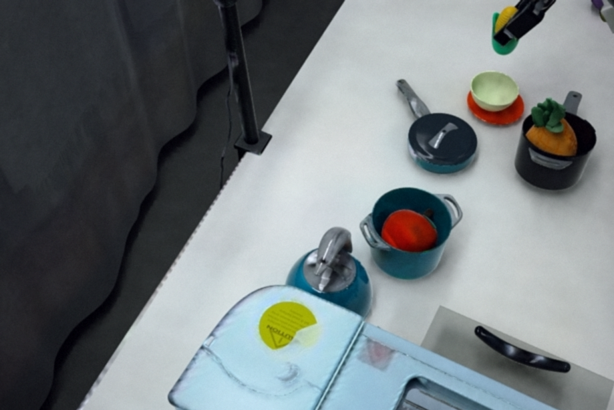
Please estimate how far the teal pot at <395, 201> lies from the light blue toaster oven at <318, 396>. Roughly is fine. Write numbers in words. forty-one centimetres
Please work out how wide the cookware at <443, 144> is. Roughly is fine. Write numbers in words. eleven centimetres
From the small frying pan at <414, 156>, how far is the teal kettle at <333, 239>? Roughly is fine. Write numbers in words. thirty centimetres
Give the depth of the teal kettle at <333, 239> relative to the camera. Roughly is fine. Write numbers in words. ninety-two centimetres
